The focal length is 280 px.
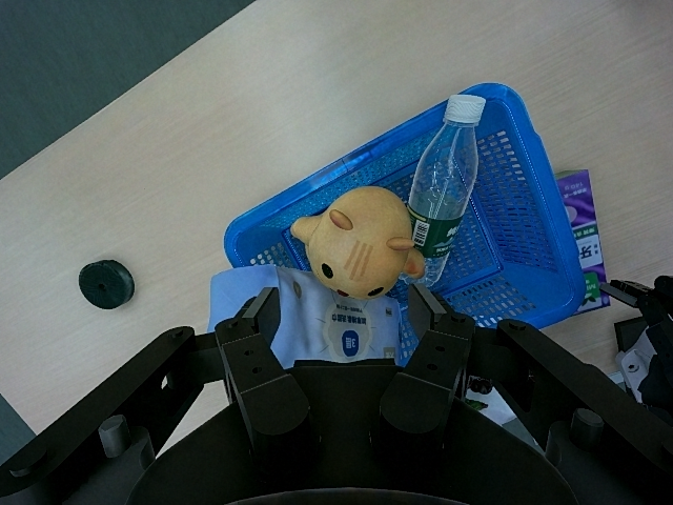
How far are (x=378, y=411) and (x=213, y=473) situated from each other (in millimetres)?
36

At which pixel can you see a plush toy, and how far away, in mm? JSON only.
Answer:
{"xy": [368, 259], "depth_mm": 215}

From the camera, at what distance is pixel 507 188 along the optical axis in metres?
0.328

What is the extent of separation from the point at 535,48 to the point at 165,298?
0.646m

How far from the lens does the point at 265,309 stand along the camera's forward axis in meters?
0.125

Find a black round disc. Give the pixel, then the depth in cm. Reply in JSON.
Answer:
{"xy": [110, 289], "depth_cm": 45.9}

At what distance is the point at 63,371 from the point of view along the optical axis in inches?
21.15

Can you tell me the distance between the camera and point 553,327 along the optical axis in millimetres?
427

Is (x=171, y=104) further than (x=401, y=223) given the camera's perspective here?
Yes

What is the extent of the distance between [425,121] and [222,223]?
321 millimetres

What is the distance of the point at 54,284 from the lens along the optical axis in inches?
19.27

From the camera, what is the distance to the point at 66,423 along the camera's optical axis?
6.4cm

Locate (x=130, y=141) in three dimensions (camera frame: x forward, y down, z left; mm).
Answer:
(414, -166, 308)

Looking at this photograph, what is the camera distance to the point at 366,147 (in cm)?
29.0

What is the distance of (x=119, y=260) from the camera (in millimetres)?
466

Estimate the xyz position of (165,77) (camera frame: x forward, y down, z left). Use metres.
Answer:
(0.388, -0.245, 0.239)

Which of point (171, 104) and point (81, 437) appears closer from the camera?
point (81, 437)

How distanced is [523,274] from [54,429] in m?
0.442

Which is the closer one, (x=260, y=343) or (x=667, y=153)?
(x=260, y=343)

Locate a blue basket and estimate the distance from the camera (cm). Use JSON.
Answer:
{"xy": [507, 116], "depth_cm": 27.2}
